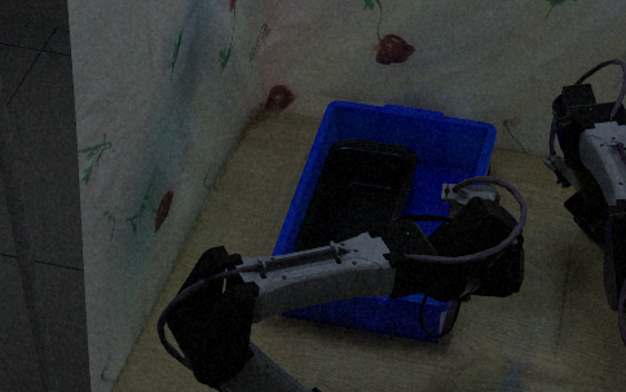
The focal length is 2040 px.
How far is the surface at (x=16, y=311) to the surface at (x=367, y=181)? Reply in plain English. That's roughly 1.11 m.
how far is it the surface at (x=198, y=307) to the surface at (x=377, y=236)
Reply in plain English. Best guess: 0.22 m.
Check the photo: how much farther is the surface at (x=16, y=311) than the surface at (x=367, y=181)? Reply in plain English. by 0.88 m
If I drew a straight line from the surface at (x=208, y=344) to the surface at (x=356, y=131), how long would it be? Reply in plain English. They're about 0.82 m apart.
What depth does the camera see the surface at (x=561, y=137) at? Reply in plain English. 2.54 m.
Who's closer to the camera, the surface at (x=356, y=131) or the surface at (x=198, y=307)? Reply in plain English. The surface at (x=198, y=307) is the nearer one.
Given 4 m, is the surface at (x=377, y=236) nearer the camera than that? Yes.
